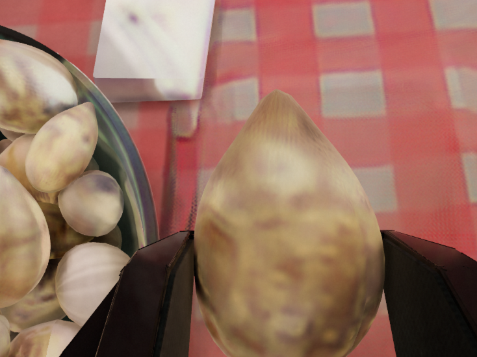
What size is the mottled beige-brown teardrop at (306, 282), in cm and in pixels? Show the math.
Actual span ≈ 4.5 cm
Edge pixels: (213, 170), (358, 345)
Apparent span = √((358 − 213)² + (345 − 170)²) = 227 px
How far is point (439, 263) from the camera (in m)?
0.079
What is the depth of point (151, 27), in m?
0.297
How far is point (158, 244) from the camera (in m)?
0.094
